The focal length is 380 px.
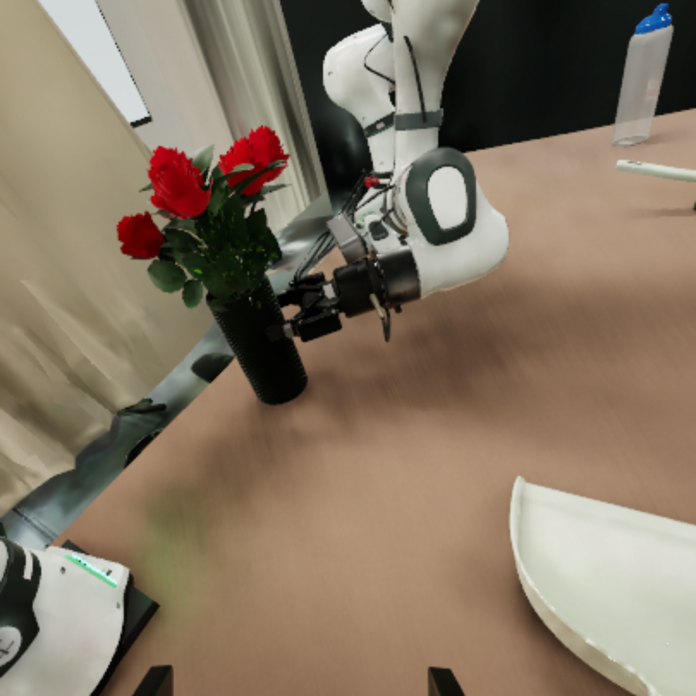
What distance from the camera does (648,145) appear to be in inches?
43.66

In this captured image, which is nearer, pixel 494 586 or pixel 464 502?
pixel 494 586

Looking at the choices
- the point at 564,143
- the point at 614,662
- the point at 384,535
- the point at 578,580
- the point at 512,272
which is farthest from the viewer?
the point at 564,143

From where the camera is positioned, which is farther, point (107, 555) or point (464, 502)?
point (107, 555)

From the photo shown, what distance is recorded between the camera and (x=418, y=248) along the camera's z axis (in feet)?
1.778

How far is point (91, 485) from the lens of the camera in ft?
5.218

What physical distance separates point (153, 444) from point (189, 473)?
0.123 m

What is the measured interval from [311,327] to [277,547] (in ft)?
0.912

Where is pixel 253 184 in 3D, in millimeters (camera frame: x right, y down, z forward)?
(-119, -191, 475)

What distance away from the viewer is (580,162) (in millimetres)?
1141

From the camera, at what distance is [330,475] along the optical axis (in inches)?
18.76

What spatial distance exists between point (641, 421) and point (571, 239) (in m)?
0.478

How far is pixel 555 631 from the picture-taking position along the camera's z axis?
284 mm

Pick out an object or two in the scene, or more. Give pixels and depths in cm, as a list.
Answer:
- dark vase (275,366): 57.1 cm
- clear water bottle (636,126): 110.7 cm

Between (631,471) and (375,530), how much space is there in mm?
266

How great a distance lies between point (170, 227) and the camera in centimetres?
48.7

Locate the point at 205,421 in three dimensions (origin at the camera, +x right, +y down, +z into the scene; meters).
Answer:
(-0.252, 0.132, 0.623)

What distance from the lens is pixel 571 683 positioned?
10.82 inches
